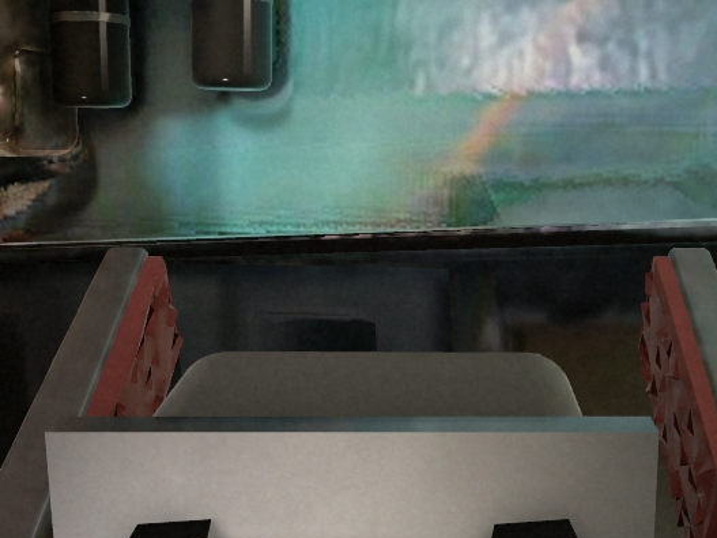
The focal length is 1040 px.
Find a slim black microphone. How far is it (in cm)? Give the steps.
Pixel: (94, 57)
Edge pixels: (50, 54), (130, 52)
Apparent size = sqrt((130 - 50)^2 + (54 - 52)^2) = 80 px
Physical size: about 2.1 cm
Distance from the camera = focal length * physical size / apparent size = 1040 * 2.1 / 80 = 27.3 cm
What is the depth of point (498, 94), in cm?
26.2
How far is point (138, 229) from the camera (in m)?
0.300
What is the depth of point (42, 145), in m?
0.285
